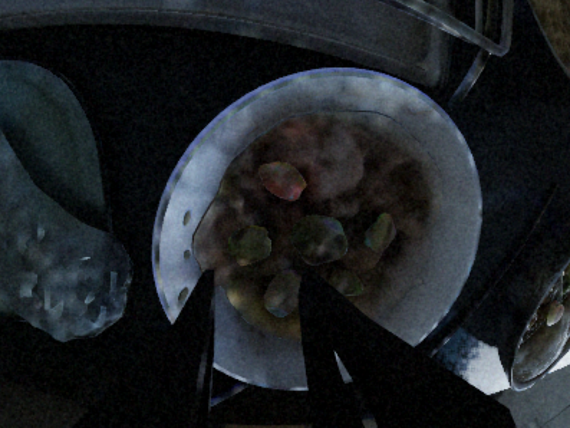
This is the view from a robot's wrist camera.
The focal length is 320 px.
camera range to the spot at x=246, y=262: 15.1cm
the metal dish rack at pixel x=461, y=30 distance from lens: 10.4cm
the spot at x=46, y=88 observed depth: 12.9cm
line length the spot at x=352, y=203 to the spot at x=46, y=88: 17.6cm
line length the spot at x=66, y=107 to the metal dish rack at pixel x=461, y=30: 19.4cm
